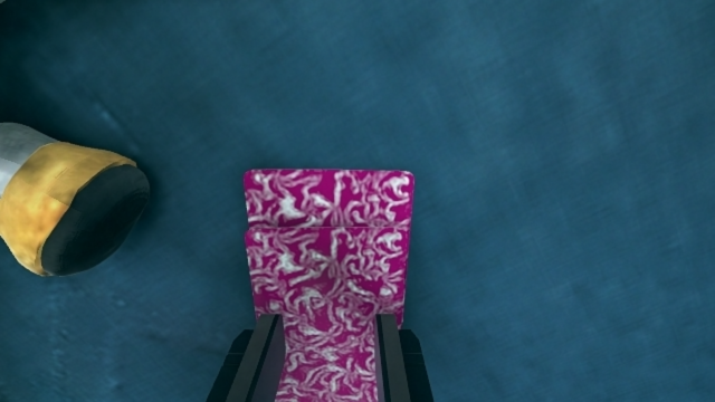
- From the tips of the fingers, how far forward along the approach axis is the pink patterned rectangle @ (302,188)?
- 0.019 metres
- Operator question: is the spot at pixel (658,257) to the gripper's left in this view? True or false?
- false
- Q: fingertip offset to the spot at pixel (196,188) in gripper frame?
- 0.045 metres to the left, 0.050 metres up, 0.020 metres forward
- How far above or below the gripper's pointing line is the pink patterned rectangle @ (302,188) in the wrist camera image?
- 0.051 metres up
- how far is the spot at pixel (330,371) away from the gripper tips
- 0.037 metres
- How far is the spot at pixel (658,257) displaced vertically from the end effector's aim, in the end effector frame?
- 0.022 metres up
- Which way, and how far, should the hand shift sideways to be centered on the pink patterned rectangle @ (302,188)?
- 0.009 metres to the left
